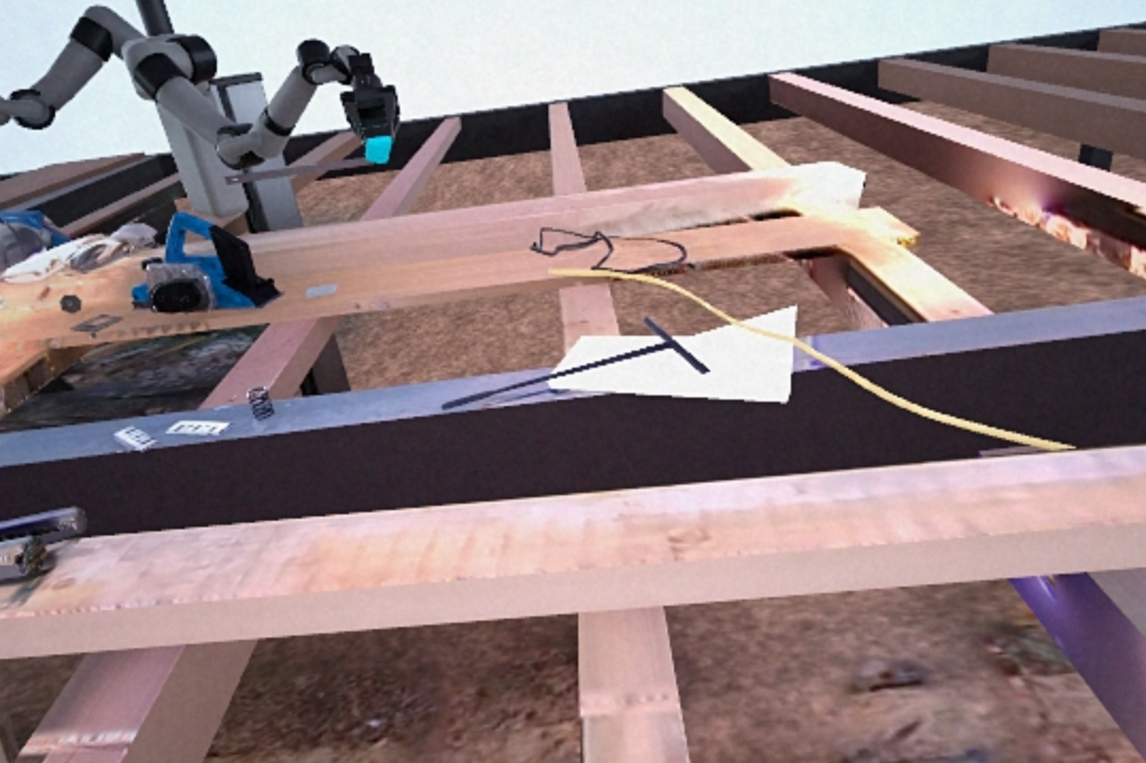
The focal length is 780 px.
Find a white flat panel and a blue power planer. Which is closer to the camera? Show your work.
White flat panel: at (766, 362), depth ≈ 94.1 cm
Blue power planer: at (166, 285), depth ≈ 134.3 cm
Comparison: 94.1 < 134.3
Closer: white flat panel
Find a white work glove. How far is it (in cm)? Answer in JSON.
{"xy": [45, 266], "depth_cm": 150.8}
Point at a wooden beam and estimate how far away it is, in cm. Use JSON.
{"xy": [162, 574], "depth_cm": 80.9}
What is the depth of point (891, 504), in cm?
76.6
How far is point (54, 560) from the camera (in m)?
0.859
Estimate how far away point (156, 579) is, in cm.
80.4
